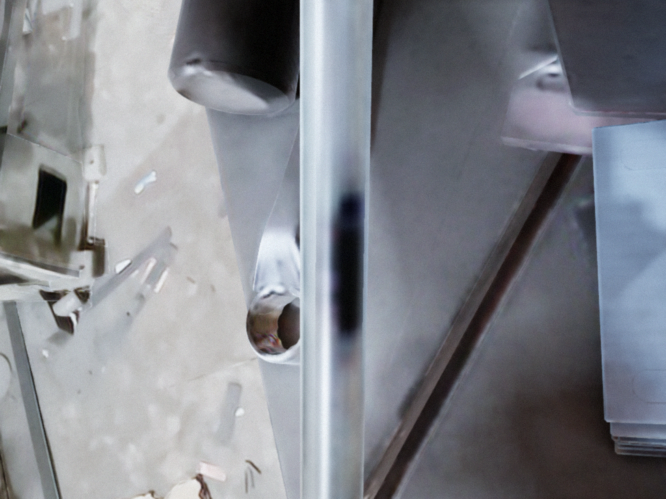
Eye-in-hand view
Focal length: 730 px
Question: Estimate depth: pixel (298, 17).
Answer: Around 295 millimeters.

Question: Pixel (275, 298) is further than pixel (333, 278) by how much?
Answer: It's 228 millimeters deeper.

Question: Give an estimate of the distance between pixel (327, 383) and pixel (330, 325).
Answer: Straight line: 5 millimeters.

Question: Depth-wise, pixel (327, 383) or pixel (631, 249): which comes first?
Answer: Pixel (327, 383) is nearer the lens.

Question: What's the z-distance of pixel (330, 325) from the camera?
Answer: The camera is 64 millimeters from pixel (330, 325).

